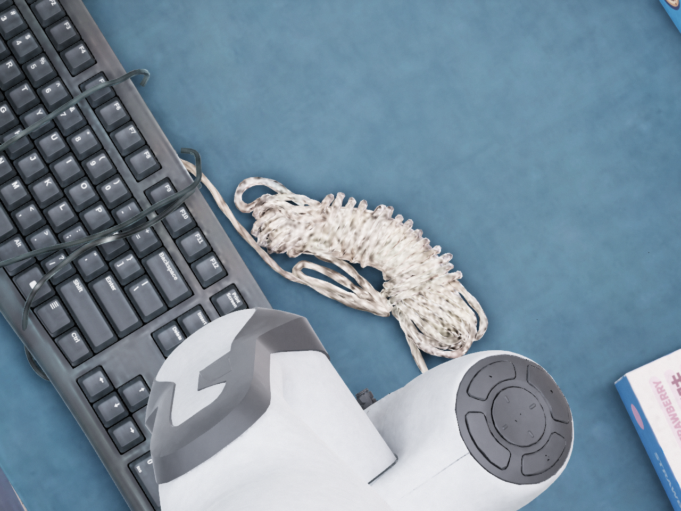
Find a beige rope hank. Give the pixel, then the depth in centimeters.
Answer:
(427, 291), 147.9 centimeters

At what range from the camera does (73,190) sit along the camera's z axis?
1.482m

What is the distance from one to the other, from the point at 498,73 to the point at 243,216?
0.199 m

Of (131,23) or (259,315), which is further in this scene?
(131,23)

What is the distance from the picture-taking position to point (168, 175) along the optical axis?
1488mm

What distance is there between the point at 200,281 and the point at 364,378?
0.418ft

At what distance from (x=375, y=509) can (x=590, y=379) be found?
62.3 cm

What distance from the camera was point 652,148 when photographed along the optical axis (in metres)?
1.536

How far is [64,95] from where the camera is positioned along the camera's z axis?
1.491 metres

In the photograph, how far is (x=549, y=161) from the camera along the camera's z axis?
1.532 metres

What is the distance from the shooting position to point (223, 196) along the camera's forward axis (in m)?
1.521

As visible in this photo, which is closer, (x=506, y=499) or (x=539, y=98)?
(x=506, y=499)

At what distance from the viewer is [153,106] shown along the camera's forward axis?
5.019 ft

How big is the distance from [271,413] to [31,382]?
532 millimetres

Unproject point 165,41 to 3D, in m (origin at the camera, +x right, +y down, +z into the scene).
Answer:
(-0.118, -0.145, 1.538)

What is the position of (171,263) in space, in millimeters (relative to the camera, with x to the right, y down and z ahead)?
(-110, 5, 1476)

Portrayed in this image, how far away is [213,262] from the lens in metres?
1.477
